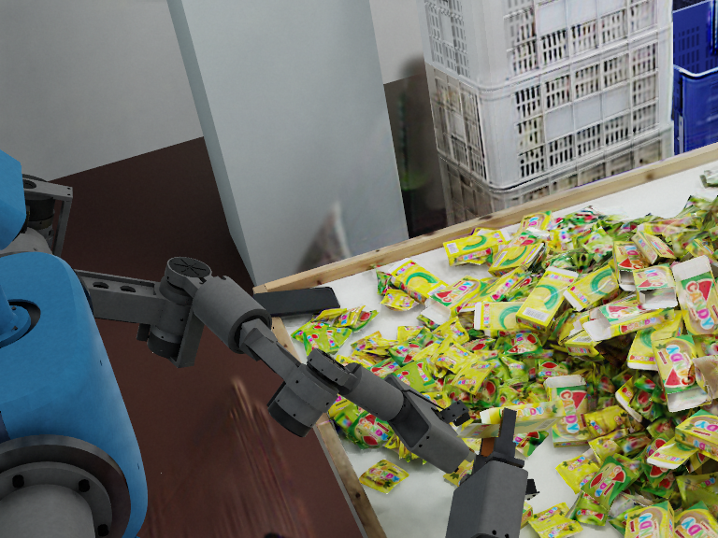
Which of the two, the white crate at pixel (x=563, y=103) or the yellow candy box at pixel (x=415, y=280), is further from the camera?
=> the white crate
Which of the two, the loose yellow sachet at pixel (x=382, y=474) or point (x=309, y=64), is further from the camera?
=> point (x=309, y=64)
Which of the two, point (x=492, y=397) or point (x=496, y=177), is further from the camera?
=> point (x=496, y=177)
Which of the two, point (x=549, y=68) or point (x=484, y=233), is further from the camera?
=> point (x=549, y=68)
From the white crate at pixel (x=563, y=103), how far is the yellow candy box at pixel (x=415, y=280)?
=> approximately 1.2 metres
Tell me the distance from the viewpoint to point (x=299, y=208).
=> approximately 3.2 metres
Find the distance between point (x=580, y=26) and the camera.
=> approximately 2.8 metres
